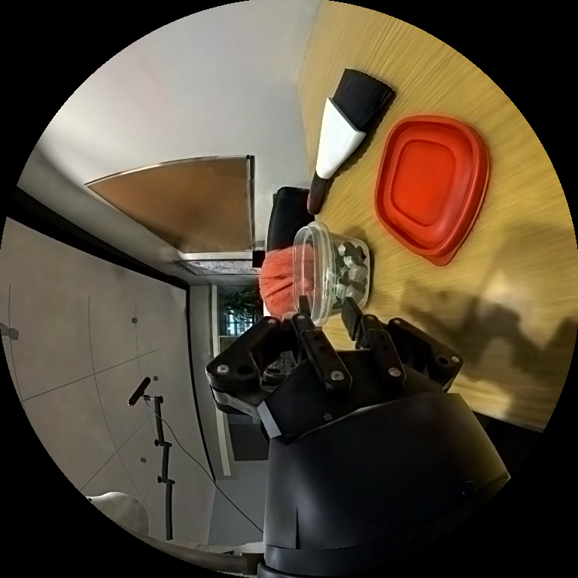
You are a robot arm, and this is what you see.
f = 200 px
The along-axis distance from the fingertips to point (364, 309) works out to 5 cm.
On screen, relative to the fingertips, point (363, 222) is higher.
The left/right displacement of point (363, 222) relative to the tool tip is 6 cm right.
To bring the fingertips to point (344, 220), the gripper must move 5 cm right, 7 cm up and 14 cm forward.
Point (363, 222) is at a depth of 23 cm.
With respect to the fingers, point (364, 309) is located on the right.
